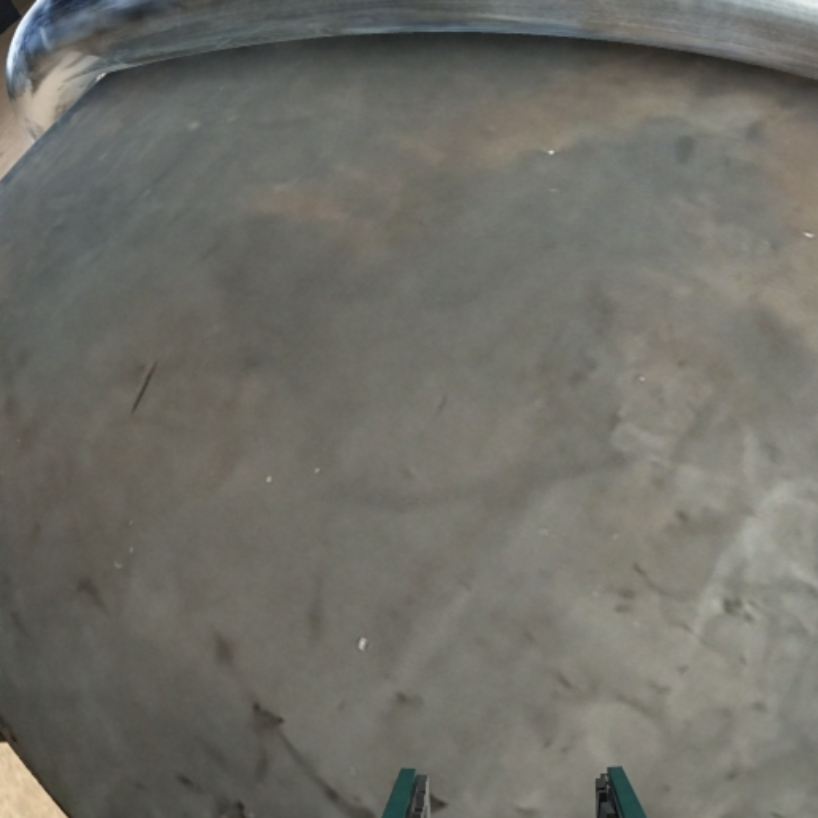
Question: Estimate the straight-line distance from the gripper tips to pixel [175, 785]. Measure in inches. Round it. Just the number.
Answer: 6

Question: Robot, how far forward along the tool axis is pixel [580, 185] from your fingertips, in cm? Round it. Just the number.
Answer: 15

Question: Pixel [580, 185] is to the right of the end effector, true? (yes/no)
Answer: yes

